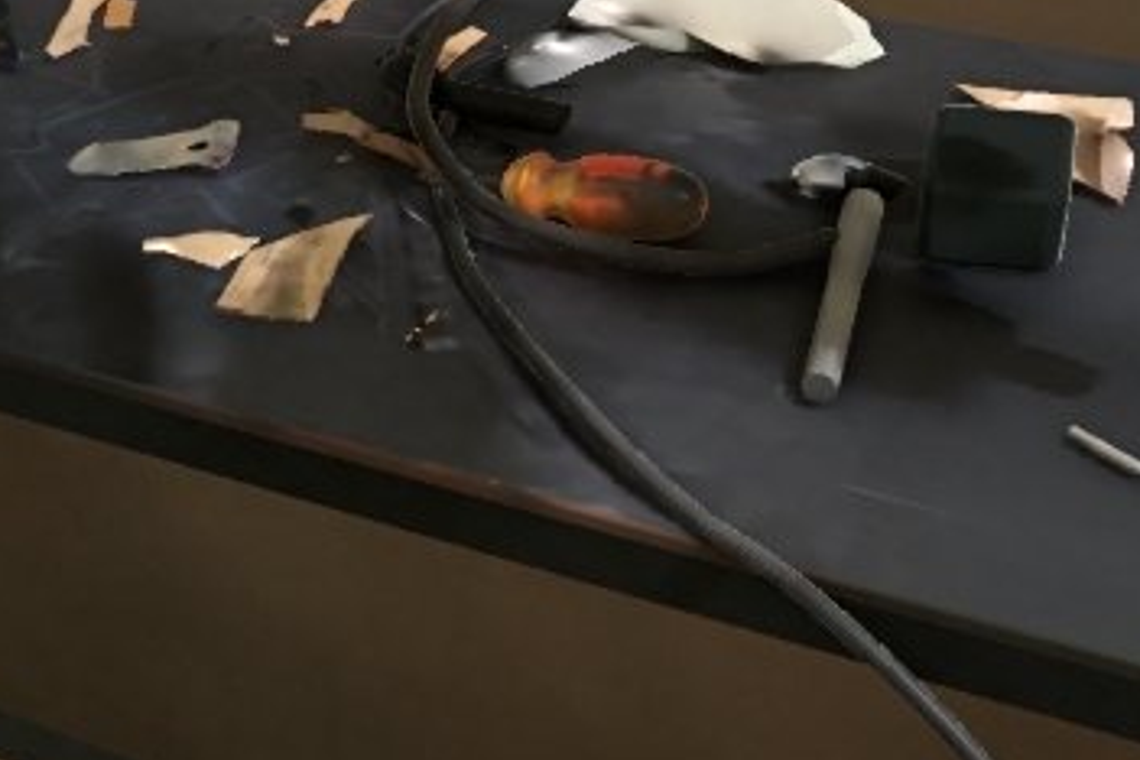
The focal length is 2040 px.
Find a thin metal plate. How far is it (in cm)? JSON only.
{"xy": [167, 147], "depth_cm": 77.8}
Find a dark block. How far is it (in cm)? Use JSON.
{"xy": [995, 157], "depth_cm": 68.4}
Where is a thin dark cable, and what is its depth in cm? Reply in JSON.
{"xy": [712, 534], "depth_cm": 59.4}
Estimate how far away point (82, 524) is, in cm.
146.8
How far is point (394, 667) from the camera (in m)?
1.394
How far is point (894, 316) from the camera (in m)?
0.675
